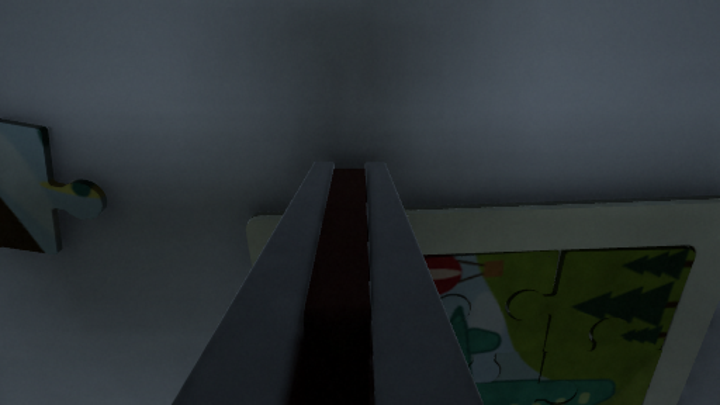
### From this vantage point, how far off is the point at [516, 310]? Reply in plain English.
The camera sees the point at [516, 310] at a depth of 9.6 centimeters.

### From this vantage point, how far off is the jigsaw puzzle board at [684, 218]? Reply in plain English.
The camera sees the jigsaw puzzle board at [684, 218] at a depth of 8.7 centimeters.

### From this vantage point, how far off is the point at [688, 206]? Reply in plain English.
The camera sees the point at [688, 206] at a depth of 8.6 centimeters.

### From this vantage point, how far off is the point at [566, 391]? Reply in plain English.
The camera sees the point at [566, 391] at a depth of 10.8 centimeters.

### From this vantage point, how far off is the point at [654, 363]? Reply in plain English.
The camera sees the point at [654, 363] at a depth of 10.4 centimeters.

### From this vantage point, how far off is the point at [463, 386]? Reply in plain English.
The camera sees the point at [463, 386] at a depth of 2.5 centimeters.

